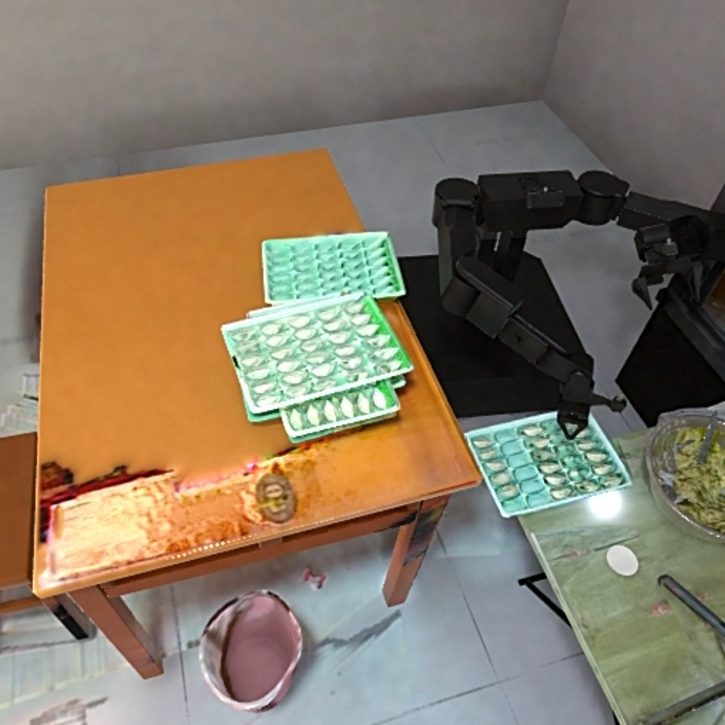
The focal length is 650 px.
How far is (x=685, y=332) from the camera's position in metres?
1.96

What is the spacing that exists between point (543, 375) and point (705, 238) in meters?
0.64

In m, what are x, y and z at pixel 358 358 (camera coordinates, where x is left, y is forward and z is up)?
(0.009, 1.296, 0.012)

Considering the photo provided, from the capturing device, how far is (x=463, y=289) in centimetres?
143.5

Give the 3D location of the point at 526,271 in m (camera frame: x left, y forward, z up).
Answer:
(-0.606, 2.402, 0.344)

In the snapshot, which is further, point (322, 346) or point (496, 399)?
point (496, 399)

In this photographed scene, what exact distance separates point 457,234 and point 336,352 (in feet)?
1.58

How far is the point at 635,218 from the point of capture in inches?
68.52

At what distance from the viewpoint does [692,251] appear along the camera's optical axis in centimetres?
164.2

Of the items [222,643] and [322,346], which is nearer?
[322,346]

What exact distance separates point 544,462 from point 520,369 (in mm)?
573

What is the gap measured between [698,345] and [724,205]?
16.00 inches

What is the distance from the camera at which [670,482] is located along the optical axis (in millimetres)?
1566

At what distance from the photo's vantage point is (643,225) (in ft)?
5.72

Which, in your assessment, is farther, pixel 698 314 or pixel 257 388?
pixel 698 314

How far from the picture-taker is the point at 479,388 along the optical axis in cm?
210.0

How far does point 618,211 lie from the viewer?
1754mm
